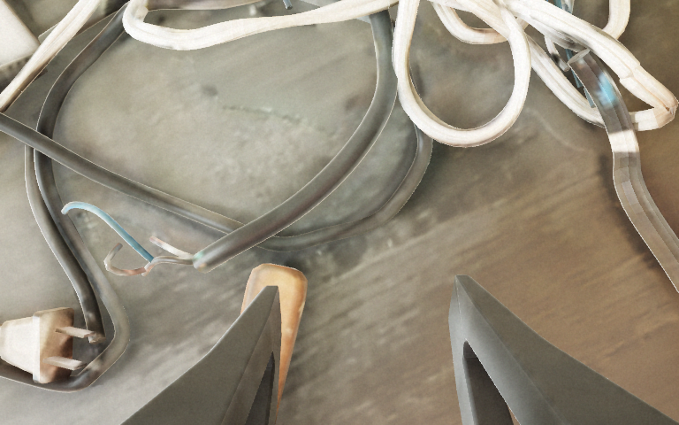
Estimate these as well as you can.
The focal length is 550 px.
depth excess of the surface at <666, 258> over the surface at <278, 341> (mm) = 79
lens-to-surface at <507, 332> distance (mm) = 92
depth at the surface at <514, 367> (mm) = 84
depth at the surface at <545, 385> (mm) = 75
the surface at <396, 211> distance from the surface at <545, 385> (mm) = 156
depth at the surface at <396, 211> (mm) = 229
